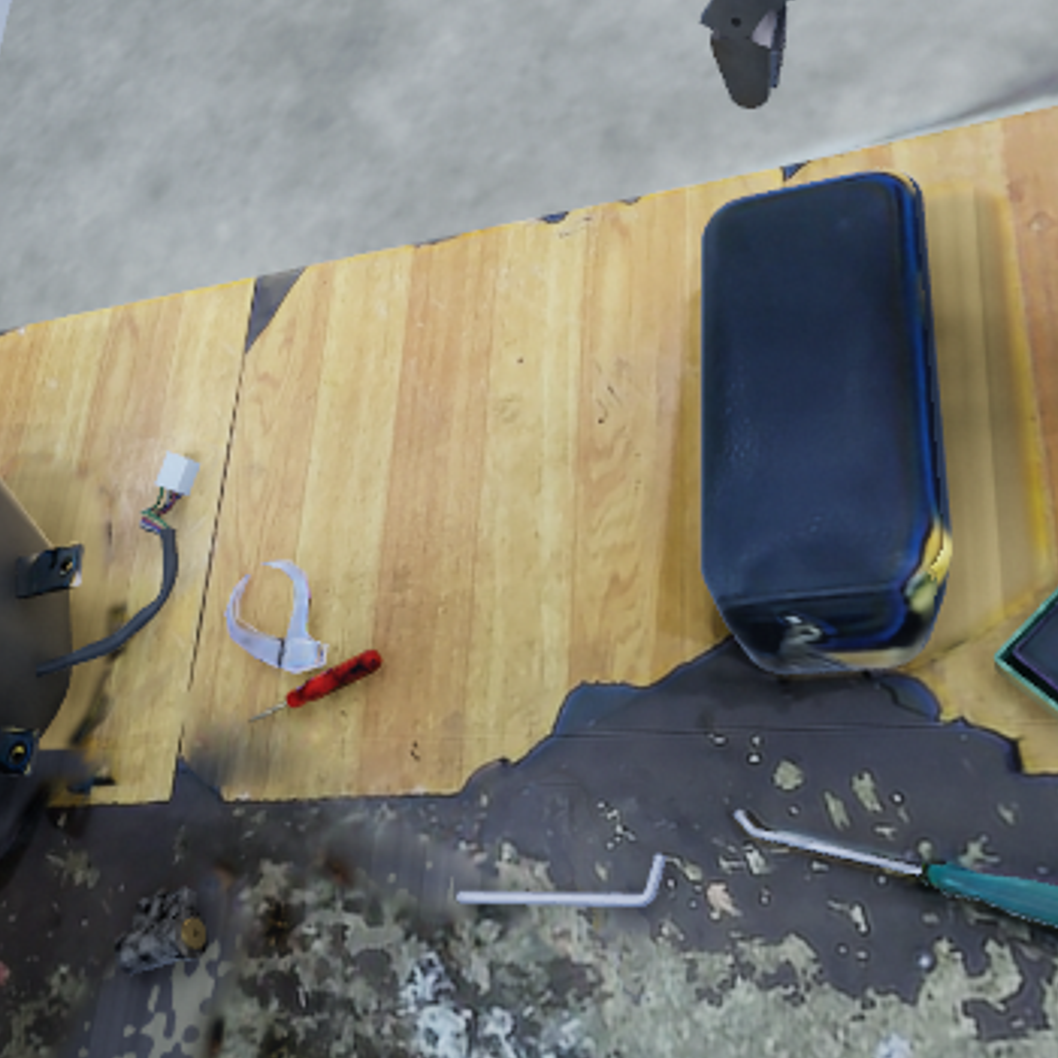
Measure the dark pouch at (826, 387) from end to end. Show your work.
Physical size ≈ 21.4 cm
Edges: (826, 179), (826, 670)
Size in the image = 670 − 179 = 491 px
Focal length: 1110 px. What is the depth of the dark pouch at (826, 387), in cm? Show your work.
Depth = focal length × physical size / size in the image = 1110 × 21.4 / 491 = 48.4 cm
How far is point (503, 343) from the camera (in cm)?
58.4
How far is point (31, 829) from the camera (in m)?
0.58
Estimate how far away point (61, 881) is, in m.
0.56
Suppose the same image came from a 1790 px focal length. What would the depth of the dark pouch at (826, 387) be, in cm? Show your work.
Depth = focal length × physical size / size in the image = 1790 × 21.4 / 491 = 78.0 cm
